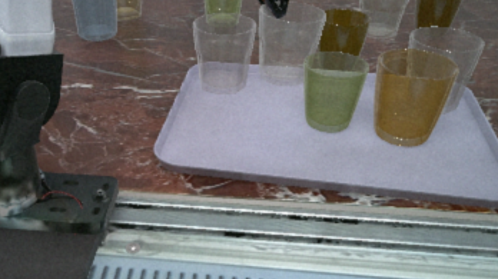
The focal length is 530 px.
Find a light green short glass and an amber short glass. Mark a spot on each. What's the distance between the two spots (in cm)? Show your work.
Light green short glass: pixel (324, 93), depth ≈ 60.4 cm
Amber short glass: pixel (401, 120), depth ≈ 58.7 cm
Difference across the image ≈ 8.7 cm
Depth difference = 60.4 - 58.7 = 1.7 cm
Straight-line distance = √(difference across the image² + depth difference²) = √(8.7² + 1.7²) = 8.9 cm
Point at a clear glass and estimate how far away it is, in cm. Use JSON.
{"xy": [304, 27], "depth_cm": 63.6}
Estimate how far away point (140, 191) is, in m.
0.55
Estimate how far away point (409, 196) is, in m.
0.53
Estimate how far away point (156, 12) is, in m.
1.02
